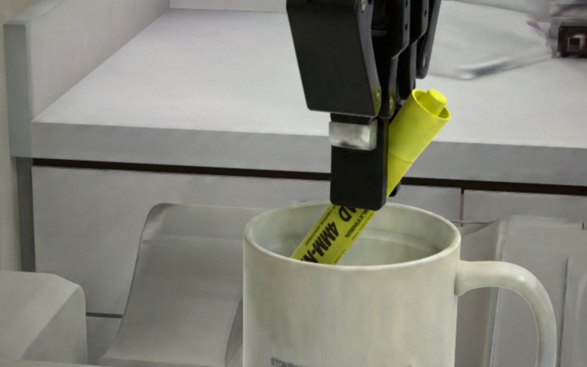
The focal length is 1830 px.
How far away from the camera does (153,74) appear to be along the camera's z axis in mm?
2070

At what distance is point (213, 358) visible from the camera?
1039 mm

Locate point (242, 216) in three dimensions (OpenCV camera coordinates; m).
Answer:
(-0.031, 0.020, 1.114)

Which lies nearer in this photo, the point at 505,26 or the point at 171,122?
the point at 171,122

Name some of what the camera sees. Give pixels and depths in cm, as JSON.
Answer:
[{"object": "flat white packaging", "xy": [478, 34], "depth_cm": 217.8}]

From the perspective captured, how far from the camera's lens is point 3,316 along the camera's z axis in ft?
3.160

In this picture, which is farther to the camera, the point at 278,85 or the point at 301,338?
the point at 278,85

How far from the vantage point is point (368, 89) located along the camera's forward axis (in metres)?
0.674

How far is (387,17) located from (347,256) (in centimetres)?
13.2

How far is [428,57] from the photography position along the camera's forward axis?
0.751 meters

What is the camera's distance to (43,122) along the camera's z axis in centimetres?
187.3

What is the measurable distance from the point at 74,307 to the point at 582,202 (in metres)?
0.874

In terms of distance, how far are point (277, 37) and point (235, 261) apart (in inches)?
46.47

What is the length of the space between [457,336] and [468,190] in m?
0.776

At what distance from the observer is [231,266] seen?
109.1 cm

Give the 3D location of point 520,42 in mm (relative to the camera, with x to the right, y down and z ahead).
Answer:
(269, -167, 2160)

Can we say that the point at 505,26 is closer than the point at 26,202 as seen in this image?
No

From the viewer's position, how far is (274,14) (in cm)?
238.5
